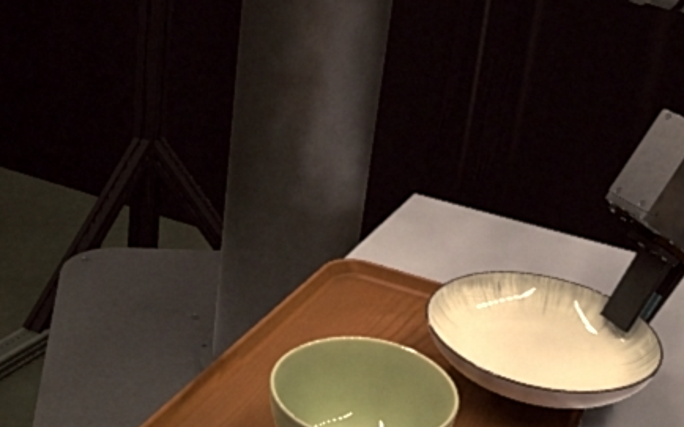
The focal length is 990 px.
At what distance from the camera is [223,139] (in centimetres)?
243.9

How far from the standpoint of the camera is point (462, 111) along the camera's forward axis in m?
2.180

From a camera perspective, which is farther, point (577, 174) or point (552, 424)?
point (577, 174)

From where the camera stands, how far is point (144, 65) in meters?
1.994

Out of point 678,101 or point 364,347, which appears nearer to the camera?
point 364,347

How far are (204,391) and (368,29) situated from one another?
437 millimetres

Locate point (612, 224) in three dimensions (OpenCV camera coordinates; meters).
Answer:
(0.565, 0.023, 2.042)

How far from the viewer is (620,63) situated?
6.519ft

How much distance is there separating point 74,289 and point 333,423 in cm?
72.7

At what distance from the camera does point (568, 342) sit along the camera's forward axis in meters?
0.780

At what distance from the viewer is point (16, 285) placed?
2.163 metres

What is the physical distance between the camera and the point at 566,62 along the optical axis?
1.999 m

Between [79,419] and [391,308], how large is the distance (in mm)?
397

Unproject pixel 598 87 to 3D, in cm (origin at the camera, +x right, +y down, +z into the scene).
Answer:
(53.1, -26.1, 201.7)

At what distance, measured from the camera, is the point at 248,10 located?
1.010 m

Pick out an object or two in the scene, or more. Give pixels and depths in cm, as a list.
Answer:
- white plate [500, 345]: 76.4 cm
- green bowl [338, 413]: 69.3 cm

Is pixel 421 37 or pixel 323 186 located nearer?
pixel 323 186

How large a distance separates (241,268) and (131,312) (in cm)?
25.5
